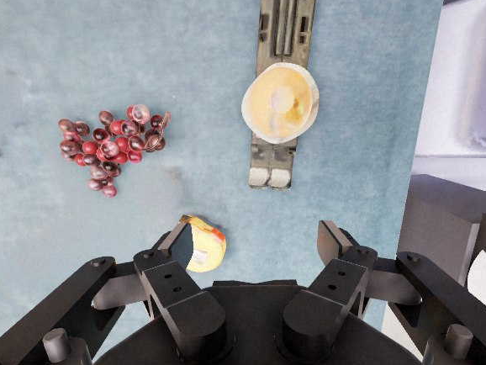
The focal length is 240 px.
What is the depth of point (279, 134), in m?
0.252
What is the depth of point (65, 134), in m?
0.287
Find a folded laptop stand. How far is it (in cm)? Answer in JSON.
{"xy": [296, 23], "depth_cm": 24.9}
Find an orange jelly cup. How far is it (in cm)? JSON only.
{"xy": [289, 95], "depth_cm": 22.2}
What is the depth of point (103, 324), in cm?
9.5
